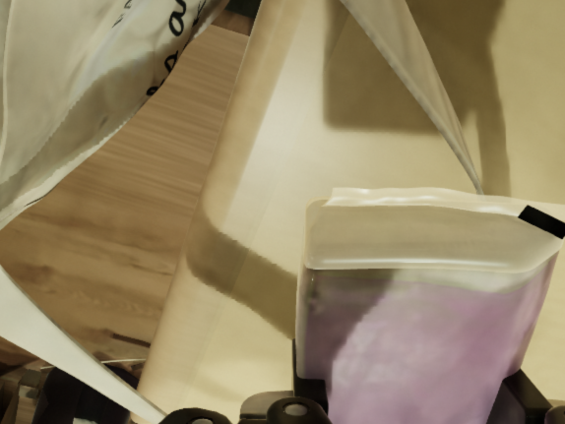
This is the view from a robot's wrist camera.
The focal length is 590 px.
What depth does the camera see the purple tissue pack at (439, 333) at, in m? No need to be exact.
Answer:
Its depth is about 0.13 m.
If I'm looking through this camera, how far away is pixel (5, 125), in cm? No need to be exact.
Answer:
Pixel (5, 125) sits about 20 cm away.
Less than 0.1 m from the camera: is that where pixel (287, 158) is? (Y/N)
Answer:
N.
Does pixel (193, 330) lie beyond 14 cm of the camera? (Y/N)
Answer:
Y.
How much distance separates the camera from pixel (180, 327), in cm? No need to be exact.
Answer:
Close to 32 cm.
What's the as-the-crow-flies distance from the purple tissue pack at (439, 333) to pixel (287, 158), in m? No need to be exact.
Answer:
~0.14 m
